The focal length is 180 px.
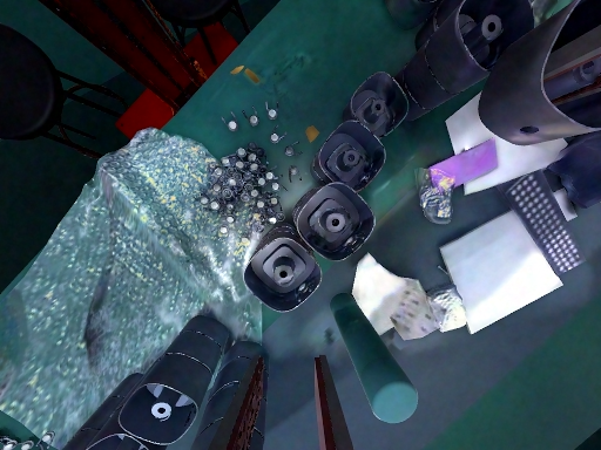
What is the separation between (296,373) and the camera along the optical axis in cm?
38.5

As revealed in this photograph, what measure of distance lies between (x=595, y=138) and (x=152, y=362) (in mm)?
932

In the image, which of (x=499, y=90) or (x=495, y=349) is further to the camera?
(x=495, y=349)

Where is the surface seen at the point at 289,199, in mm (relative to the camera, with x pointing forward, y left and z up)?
(323, 20, 46)

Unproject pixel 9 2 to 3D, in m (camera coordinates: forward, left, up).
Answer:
(0.813, 1.322, 1.012)

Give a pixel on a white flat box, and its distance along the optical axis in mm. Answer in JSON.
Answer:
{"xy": [495, 254], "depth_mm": 378}

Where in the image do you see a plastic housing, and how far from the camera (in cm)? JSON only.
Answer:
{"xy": [357, 212], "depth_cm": 24.8}

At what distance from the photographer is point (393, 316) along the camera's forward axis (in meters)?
0.376

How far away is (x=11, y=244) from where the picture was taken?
3.143 feet

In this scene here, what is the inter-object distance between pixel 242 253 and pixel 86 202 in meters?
0.259

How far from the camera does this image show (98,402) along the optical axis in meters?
0.344

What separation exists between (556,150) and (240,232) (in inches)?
25.05

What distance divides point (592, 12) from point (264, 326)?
510 mm

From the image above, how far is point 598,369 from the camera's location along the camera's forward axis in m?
0.464

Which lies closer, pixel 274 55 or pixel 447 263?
pixel 274 55

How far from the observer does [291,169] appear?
0.310 m

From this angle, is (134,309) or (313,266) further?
(134,309)

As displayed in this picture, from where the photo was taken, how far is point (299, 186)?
32.1cm

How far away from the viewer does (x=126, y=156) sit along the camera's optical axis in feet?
0.930

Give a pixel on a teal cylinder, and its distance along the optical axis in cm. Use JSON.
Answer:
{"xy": [391, 397], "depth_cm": 18.6}
